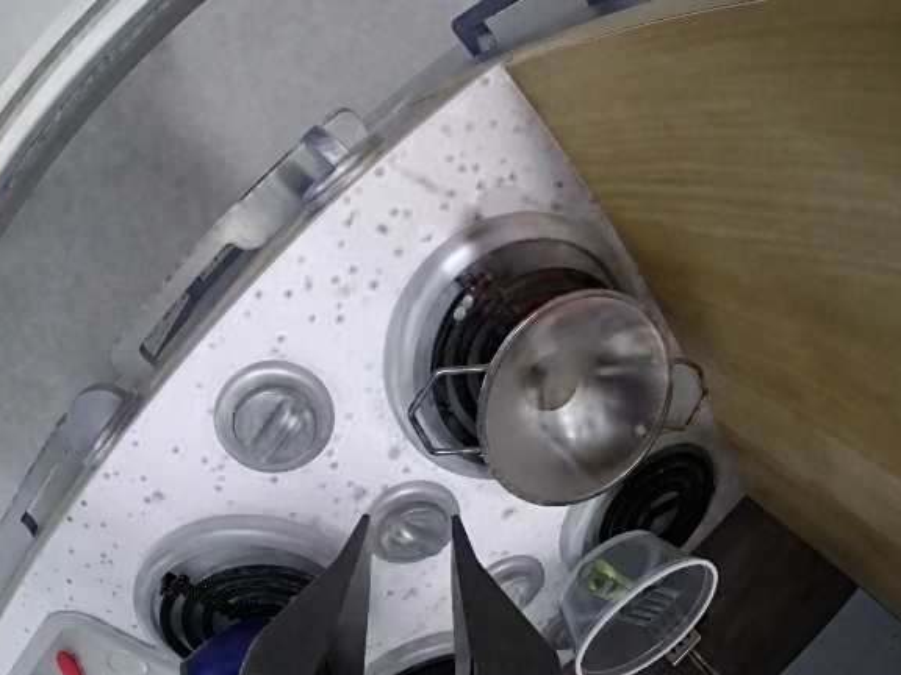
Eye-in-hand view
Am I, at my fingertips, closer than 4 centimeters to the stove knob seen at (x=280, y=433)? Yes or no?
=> No
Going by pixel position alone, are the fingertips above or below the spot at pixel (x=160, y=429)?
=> Below
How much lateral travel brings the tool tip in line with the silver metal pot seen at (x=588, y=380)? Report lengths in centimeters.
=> 8.2 centimeters to the right
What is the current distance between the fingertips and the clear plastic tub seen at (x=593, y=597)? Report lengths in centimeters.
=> 14.8 centimeters
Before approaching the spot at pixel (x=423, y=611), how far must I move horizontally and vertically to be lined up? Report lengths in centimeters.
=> 0.0 centimeters to the right, 12.1 centimeters down
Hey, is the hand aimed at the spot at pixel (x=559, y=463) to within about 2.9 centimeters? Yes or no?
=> No
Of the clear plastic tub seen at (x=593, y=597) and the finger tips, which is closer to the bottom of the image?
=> The clear plastic tub seen at (x=593, y=597)
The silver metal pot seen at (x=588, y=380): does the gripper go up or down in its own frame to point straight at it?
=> Up
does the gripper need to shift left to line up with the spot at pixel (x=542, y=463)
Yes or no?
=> No
